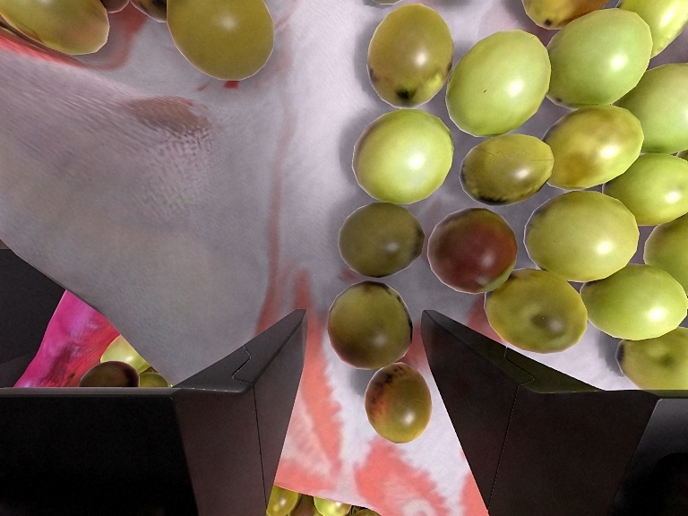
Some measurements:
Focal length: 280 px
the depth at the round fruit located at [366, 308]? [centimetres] 9.4 centimetres
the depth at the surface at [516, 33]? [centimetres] 9.1 centimetres
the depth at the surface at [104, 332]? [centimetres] 17.5 centimetres
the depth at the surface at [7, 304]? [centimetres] 28.0 centimetres
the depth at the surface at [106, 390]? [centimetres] 3.5 centimetres
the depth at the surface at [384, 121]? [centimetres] 9.3 centimetres
